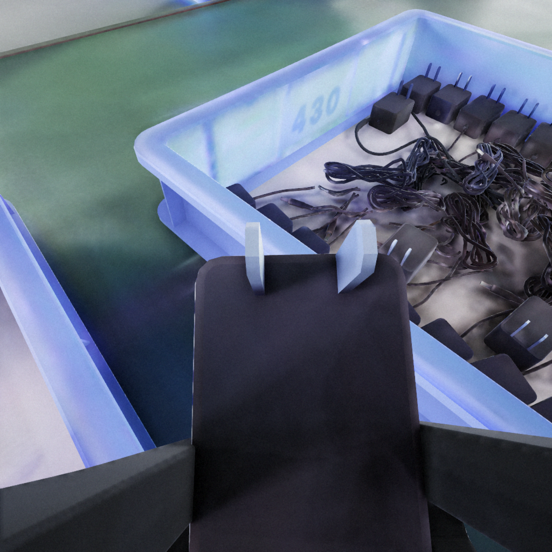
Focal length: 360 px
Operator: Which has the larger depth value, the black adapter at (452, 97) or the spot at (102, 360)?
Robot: The black adapter at (452, 97), I'd say.
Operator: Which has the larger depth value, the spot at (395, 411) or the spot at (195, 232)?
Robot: The spot at (195, 232), I'd say.
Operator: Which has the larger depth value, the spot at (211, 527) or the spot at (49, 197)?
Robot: The spot at (49, 197), I'd say.
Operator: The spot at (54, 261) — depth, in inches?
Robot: The depth is 12.5in.
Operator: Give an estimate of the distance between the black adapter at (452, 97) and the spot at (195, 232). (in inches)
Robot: I'd say 14.2in.
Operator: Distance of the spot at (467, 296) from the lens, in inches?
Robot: It's 11.9in away.
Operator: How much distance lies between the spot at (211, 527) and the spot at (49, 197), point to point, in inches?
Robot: 15.8in
